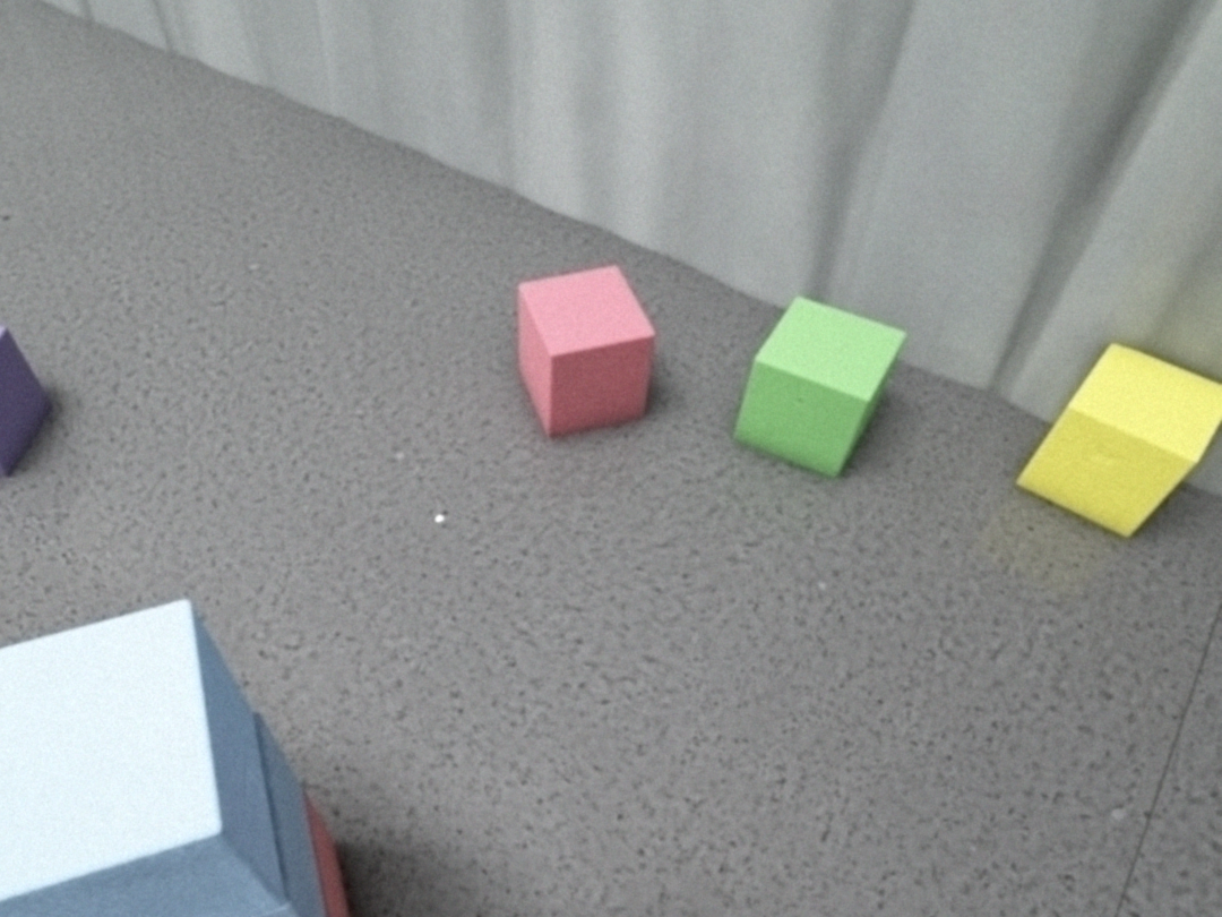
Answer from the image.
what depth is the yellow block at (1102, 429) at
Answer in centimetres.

38.0 centimeters from the camera.

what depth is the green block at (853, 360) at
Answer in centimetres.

40.2 centimeters from the camera.

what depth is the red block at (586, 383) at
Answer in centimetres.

42.6 centimeters from the camera.

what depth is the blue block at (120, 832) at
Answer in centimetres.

16.7 centimeters from the camera.

